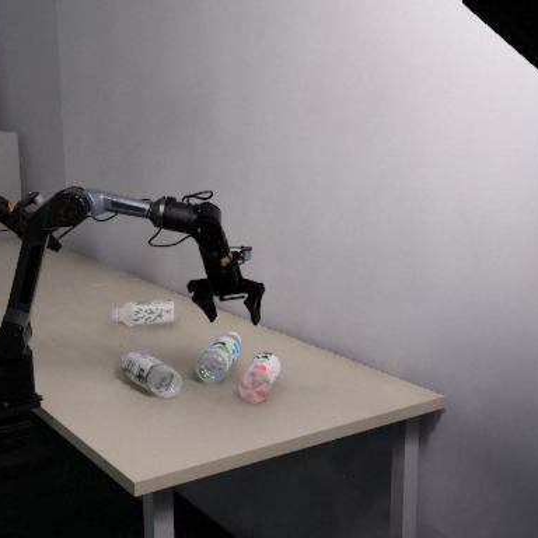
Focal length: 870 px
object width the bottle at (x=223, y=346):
0.2 feet
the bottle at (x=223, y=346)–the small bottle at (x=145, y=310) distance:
1.4 feet
